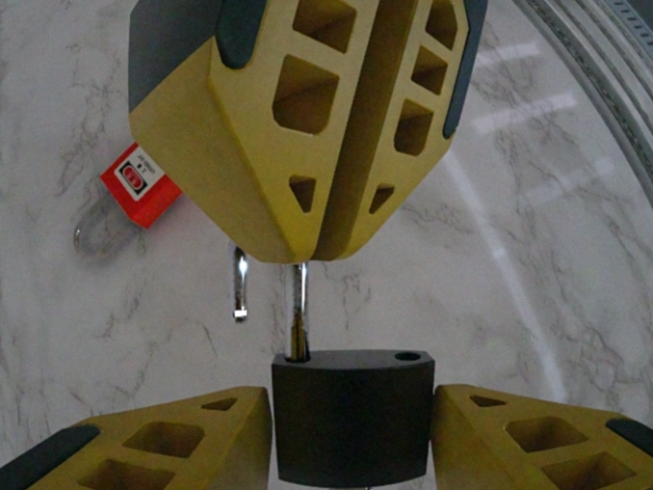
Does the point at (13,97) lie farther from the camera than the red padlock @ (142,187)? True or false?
True
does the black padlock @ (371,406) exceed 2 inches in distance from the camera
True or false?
True
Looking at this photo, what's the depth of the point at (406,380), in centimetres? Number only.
6.8
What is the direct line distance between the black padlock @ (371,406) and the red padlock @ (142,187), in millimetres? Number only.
172
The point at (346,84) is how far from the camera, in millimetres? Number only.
54
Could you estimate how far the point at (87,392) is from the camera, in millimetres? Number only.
181
